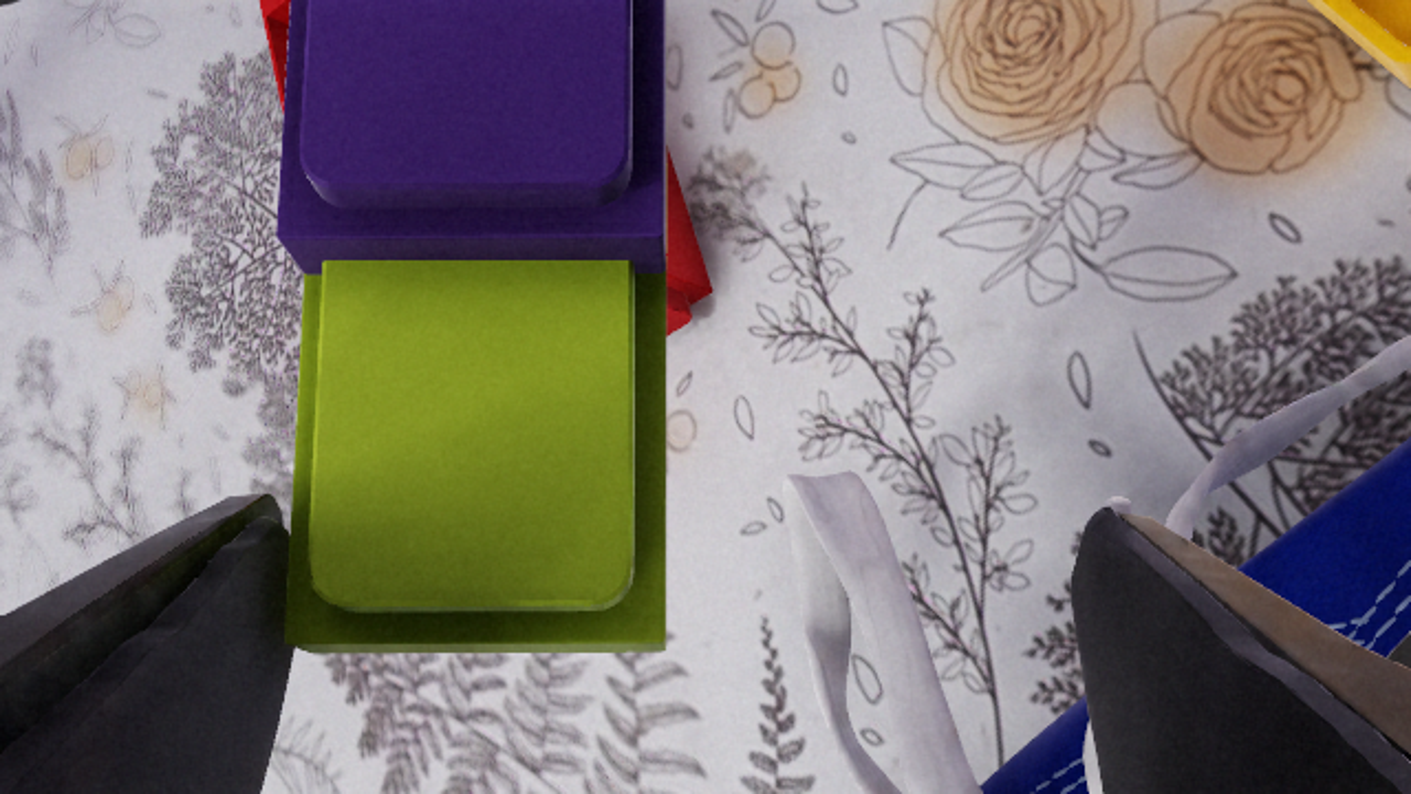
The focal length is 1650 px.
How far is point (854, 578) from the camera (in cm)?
21.2
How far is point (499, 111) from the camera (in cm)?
13.2
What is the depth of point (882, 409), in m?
0.28
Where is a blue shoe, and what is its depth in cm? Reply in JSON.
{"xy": [832, 576], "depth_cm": 24.4}
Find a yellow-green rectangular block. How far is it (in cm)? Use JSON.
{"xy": [448, 534], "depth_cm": 13.5}
